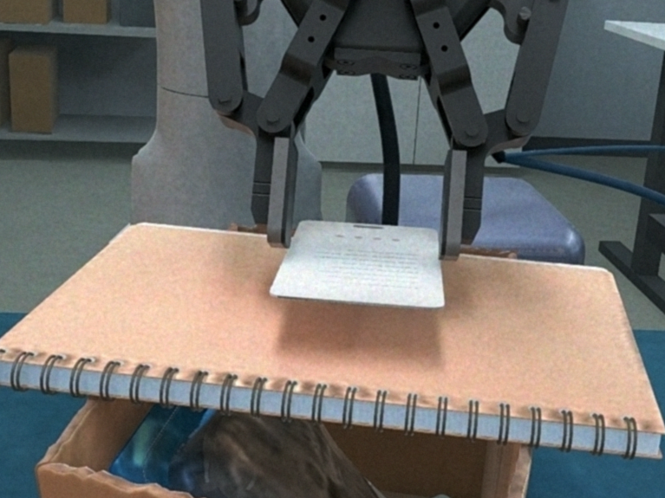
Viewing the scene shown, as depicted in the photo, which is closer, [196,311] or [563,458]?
[196,311]

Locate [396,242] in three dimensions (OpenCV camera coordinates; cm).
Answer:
(2.5, -0.3, 39.7)

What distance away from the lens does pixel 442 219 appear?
0.365 meters

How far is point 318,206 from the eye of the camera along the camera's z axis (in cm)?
81.4

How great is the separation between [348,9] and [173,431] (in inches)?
6.51

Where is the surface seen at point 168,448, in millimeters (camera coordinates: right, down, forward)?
(-58, 71, 363)

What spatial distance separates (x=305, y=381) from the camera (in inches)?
12.65

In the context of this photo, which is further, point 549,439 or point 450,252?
point 450,252

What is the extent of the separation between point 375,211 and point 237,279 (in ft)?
1.838

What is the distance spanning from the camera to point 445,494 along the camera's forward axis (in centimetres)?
53.1

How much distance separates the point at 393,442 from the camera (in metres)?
0.528

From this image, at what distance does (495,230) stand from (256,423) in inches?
22.94

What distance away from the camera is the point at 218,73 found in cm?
36.9

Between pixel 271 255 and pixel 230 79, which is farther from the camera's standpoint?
pixel 271 255

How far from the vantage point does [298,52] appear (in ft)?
1.192

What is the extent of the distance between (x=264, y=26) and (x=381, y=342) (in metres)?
0.428

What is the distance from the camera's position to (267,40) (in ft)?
2.415
